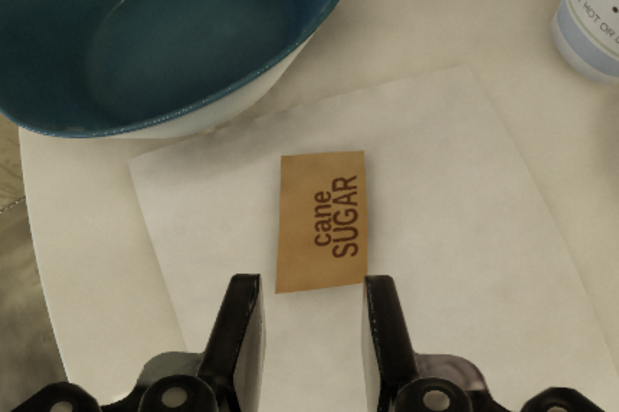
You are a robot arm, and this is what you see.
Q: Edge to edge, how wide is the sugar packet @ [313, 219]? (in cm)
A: 3.7 cm
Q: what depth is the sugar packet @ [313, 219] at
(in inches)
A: 7.0 in
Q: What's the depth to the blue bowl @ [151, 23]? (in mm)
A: 207 mm
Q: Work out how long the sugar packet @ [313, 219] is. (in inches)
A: 2.3 in
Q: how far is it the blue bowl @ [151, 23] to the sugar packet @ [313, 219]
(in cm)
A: 14.9 cm
